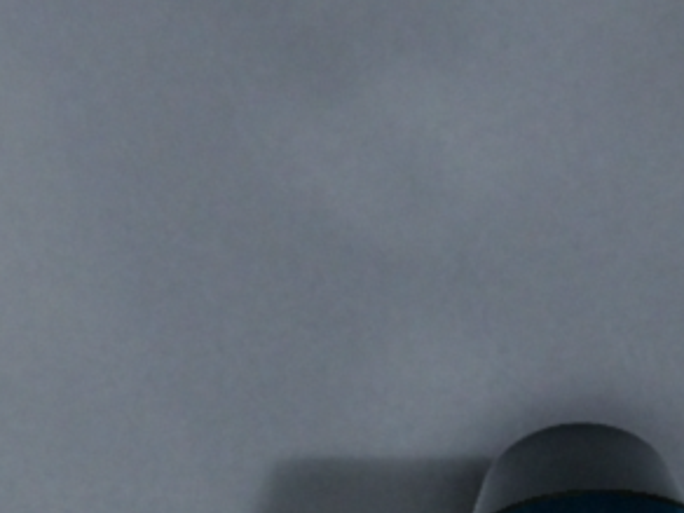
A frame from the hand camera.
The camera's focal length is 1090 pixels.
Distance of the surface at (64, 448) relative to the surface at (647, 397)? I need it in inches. about 2.8 in
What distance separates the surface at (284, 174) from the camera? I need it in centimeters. about 11.9 cm
